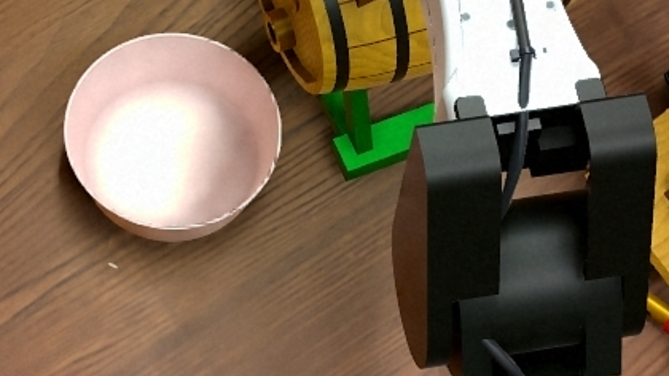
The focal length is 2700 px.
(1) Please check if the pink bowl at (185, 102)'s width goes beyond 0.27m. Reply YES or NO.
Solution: NO
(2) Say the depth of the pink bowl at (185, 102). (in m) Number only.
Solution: 1.54
